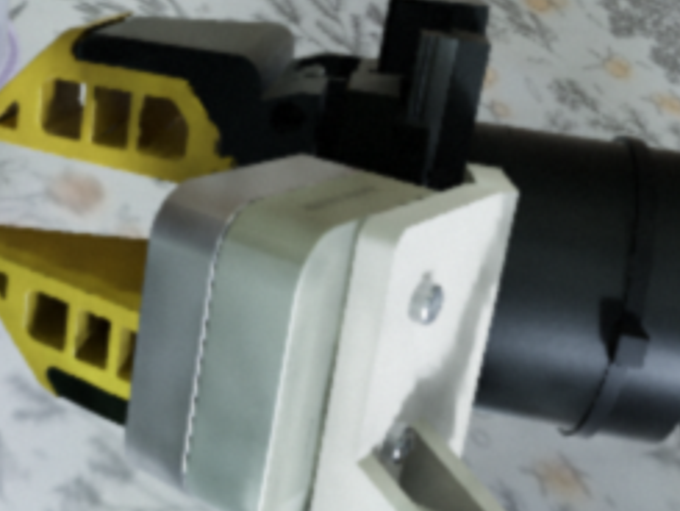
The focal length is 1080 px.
The camera's distance to point (x=95, y=59) comes out to 19.5 cm.
From the look of it, point (x=145, y=118) is 19.8 cm from the camera.
The depth of point (x=567, y=6) is 53.0 cm.
Between point (x=165, y=262) and point (x=428, y=140), the one closer to the camera is point (x=165, y=262).
